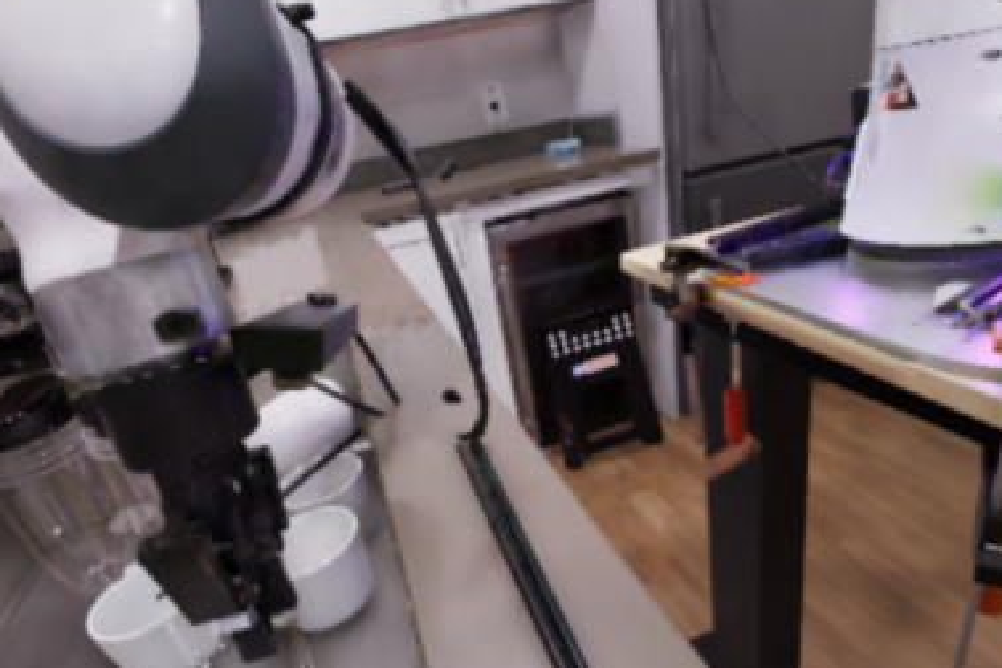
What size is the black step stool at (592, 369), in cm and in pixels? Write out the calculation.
True size ≈ 45.1 cm
Endpoints: (578, 313), (613, 447)
Size in pixels = √((613 − 578)² + (447 − 313)²) = 138 px
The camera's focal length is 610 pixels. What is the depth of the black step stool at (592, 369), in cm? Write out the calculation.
Depth = focal length × true size ÷ size in pixels = 610 × 45.1 ÷ 138 = 199.4 cm
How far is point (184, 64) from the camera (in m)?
0.18
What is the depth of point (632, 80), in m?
1.81
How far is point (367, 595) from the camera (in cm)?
53.0
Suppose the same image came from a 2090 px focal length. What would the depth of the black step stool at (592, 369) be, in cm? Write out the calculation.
Depth = focal length × true size ÷ size in pixels = 2090 × 45.1 ÷ 138 = 683.0 cm
